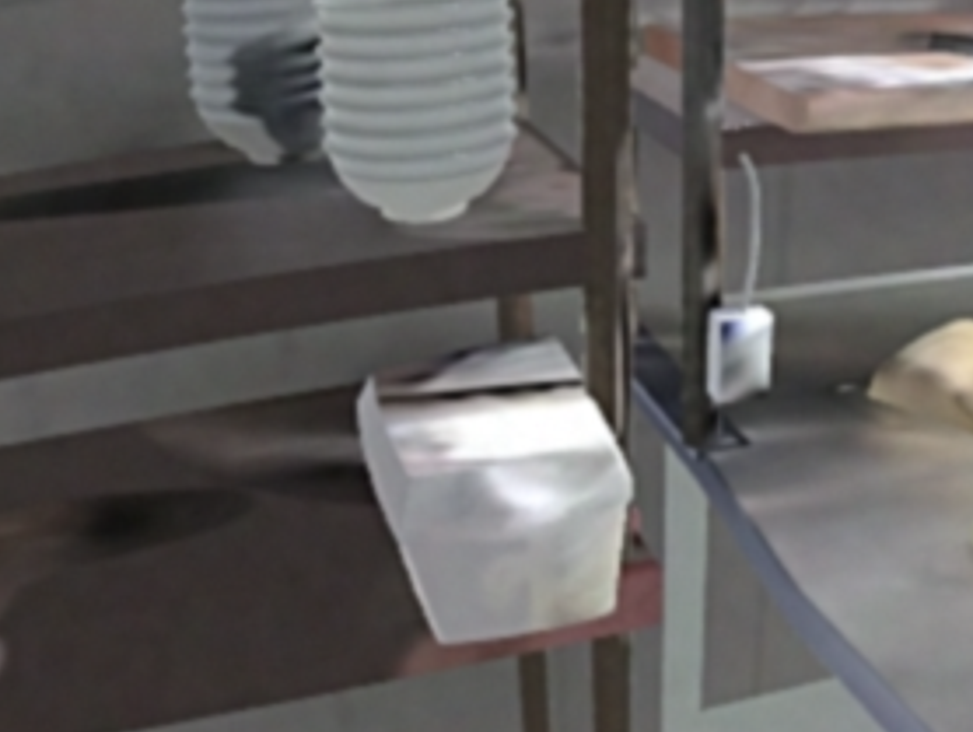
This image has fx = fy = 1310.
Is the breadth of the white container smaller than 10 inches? Yes
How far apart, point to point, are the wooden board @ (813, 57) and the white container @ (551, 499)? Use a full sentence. The Euclidean distance from the wooden board @ (813, 57) to the white container @ (551, 499) measures 20 inches.
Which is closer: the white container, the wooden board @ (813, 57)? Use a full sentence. Of the wooden board @ (813, 57) and the white container, the one nearer the lens is the white container.
